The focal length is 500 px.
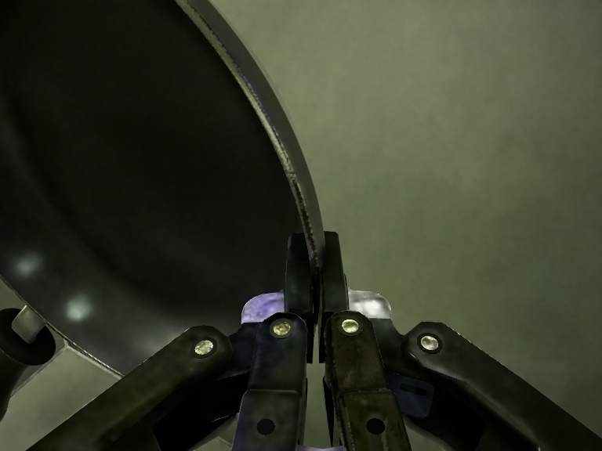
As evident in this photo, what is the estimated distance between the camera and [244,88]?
0.12 metres

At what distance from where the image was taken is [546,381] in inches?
12.06

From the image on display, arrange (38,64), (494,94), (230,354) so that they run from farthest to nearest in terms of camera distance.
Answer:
(494,94), (38,64), (230,354)

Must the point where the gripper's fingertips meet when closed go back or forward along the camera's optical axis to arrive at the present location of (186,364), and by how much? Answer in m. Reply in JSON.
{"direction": "back", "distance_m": 0.052}

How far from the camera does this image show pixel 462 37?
0.742 ft

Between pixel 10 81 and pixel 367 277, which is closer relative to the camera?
pixel 10 81

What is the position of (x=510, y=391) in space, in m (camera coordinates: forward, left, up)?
(0.105, -0.044, -0.035)

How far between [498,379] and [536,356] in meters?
0.22

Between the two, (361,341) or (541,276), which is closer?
(361,341)

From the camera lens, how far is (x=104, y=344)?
0.823 ft

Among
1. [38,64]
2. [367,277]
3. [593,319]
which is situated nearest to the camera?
[38,64]

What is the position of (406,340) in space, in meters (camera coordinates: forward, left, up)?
(0.117, -0.025, -0.027)

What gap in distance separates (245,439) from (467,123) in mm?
201

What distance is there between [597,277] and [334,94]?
168 millimetres

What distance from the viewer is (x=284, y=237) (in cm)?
18.3

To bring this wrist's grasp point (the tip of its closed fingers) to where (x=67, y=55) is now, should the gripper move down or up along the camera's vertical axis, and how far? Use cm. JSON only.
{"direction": "up", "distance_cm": 7.4}

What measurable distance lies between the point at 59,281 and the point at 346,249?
0.17 metres

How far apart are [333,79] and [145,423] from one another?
0.683 feet

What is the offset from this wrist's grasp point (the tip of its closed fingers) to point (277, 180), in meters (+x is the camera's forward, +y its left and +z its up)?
(0.006, 0.012, 0.025)

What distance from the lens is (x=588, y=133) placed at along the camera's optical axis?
22.3 centimetres

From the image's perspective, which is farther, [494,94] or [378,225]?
[378,225]

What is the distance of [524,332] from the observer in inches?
11.62

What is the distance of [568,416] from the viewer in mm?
100

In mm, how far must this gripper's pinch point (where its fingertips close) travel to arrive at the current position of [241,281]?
56

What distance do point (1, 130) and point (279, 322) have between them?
0.614ft

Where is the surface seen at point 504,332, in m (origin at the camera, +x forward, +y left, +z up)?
(0.302, -0.124, -0.065)

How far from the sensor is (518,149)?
0.791ft
